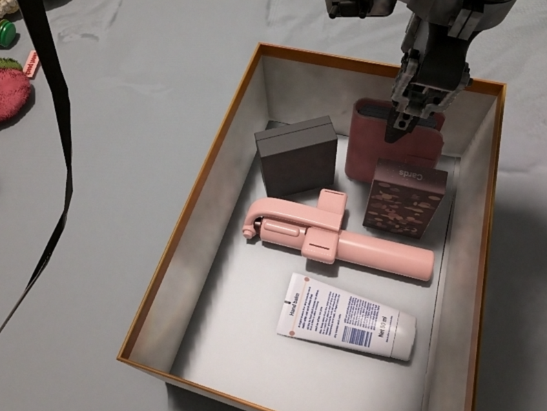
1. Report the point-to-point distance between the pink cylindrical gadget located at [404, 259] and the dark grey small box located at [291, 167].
I'd say 5.1 inches.
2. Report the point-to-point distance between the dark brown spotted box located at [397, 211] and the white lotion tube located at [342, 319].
I'd say 4.1 inches.
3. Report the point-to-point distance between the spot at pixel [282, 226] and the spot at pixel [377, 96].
I'd say 6.0 inches.
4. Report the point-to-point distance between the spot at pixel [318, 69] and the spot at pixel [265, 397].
I'd say 11.4 inches.
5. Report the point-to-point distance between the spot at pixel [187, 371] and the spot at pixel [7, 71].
I'd say 16.8 inches.
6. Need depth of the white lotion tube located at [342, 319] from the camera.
14.9 inches.
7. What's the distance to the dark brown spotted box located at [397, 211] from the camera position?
Roughly 15.2 inches from the viewpoint.
